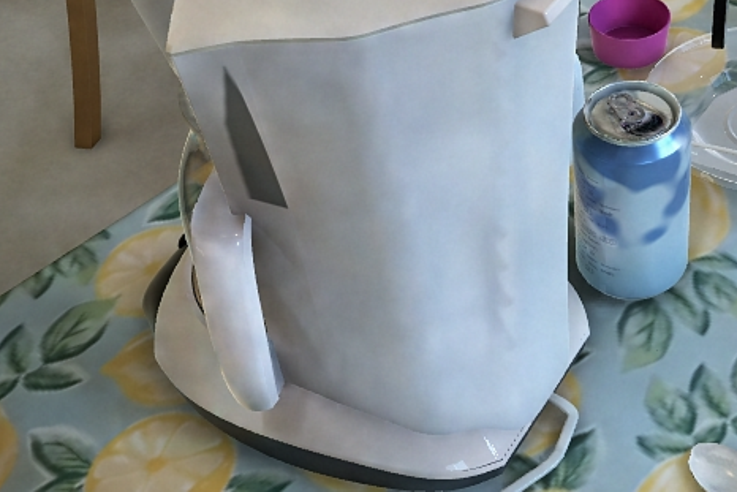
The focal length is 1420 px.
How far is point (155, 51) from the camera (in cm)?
233.8
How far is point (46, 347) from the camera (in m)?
0.830
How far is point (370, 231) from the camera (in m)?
0.631
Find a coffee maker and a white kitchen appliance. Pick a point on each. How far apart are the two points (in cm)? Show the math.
Coffee maker: pixel (215, 234), depth ≈ 63.9 cm
White kitchen appliance: pixel (394, 95), depth ≈ 57.7 cm
Gap in the image plane ≈ 10.7 cm
Depth gap = 63.9 - 57.7 = 6.2 cm
Straight-line distance = √(gap in the image plane² + depth gap²) = √(10.7² + 6.2²) = 12.4 cm
